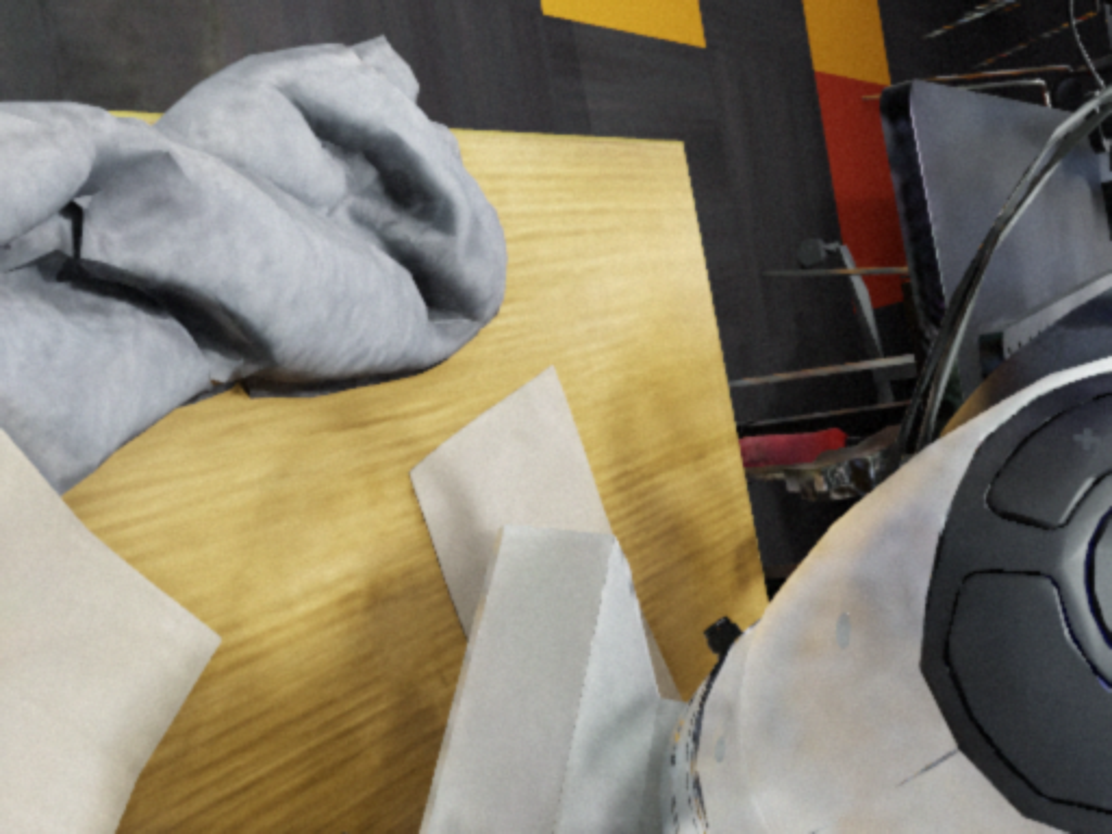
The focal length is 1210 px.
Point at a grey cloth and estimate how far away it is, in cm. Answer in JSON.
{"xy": [146, 309], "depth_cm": 30.9}
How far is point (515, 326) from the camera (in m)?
0.471
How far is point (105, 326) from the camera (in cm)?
29.9
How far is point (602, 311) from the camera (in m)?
0.525
